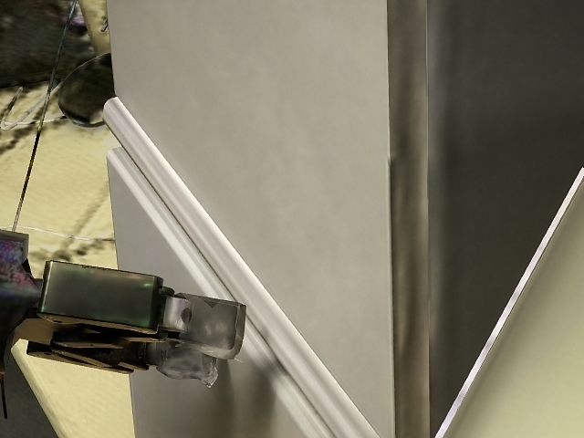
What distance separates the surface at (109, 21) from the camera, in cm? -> 132.1
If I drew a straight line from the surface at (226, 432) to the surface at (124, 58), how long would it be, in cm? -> 22.2
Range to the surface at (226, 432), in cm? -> 127.9
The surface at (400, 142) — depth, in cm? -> 96.8
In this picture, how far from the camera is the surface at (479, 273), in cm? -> 102.4
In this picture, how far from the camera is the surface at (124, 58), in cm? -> 131.2
